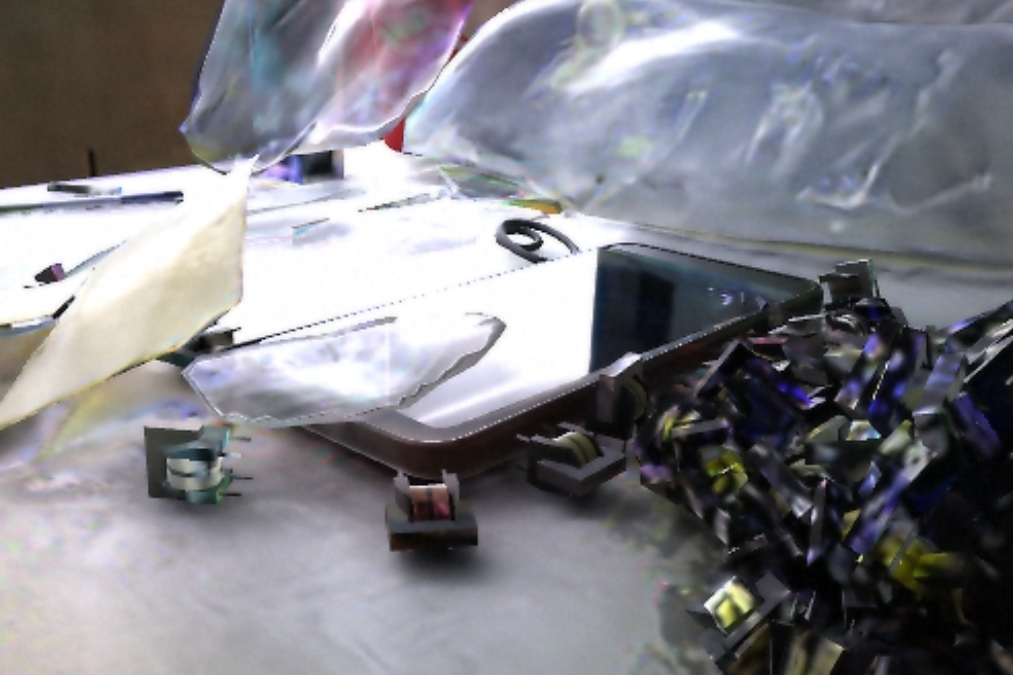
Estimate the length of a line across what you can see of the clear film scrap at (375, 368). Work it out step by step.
Physical size ≈ 6.2 cm
Endpoints: (203, 404), (493, 344)
Size in the image = sqrt((493 - 203)^2 + (404 - 344)^2) = 296 px
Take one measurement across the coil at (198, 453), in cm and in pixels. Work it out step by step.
Physical size ≈ 1.5 cm
Endpoints: (198, 422), (198, 504)
Size in the image = 504 - 422 = 82 px
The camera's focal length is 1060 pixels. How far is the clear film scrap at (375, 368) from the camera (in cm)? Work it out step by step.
Distance from the camera = focal length * physical size / size in the image = 1060 * 6.2 / 296 = 22.2 cm
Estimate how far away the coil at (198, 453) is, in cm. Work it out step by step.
Distance from the camera = focal length * physical size / size in the image = 1060 * 1.5 / 82 = 19.4 cm
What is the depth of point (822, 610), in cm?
16.8
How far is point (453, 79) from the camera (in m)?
0.507
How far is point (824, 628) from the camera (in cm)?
16.5
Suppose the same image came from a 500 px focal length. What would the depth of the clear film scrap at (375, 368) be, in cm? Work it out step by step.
Distance from the camera = focal length * physical size / size in the image = 500 * 6.2 / 296 = 10.5 cm
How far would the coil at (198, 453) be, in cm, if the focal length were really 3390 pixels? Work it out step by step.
Distance from the camera = focal length * physical size / size in the image = 3390 * 1.5 / 82 = 62.0 cm
